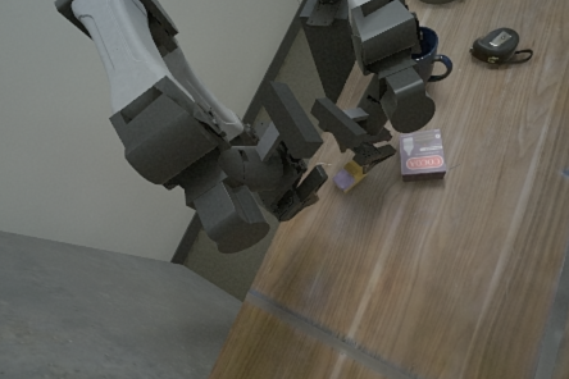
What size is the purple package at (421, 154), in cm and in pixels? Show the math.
Physical size ~ 9.4 cm
Edge pixels: (420, 132), (424, 180)
Apparent size = sqrt((424 - 420)**2 + (180 - 132)**2) = 48 px
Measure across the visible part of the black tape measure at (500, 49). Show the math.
Physical size ~ 7.1 cm
Edge pixels: (498, 28), (502, 65)
Apparent size = sqrt((502 - 498)**2 + (65 - 28)**2) = 37 px
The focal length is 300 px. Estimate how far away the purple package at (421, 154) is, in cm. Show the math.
Depth = focal length * physical size / apparent size = 300 * 9.4 / 48 = 58.8 cm
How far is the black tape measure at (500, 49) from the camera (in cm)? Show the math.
Depth = focal length * physical size / apparent size = 300 * 7.1 / 37 = 57.6 cm
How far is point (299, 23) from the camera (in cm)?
198.9
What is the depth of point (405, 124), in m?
0.411
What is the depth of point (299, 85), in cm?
190.0
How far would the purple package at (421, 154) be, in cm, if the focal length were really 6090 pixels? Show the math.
Depth = focal length * physical size / apparent size = 6090 * 9.4 / 48 = 1192.6 cm
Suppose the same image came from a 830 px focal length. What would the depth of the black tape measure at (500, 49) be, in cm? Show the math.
Depth = focal length * physical size / apparent size = 830 * 7.1 / 37 = 159.3 cm
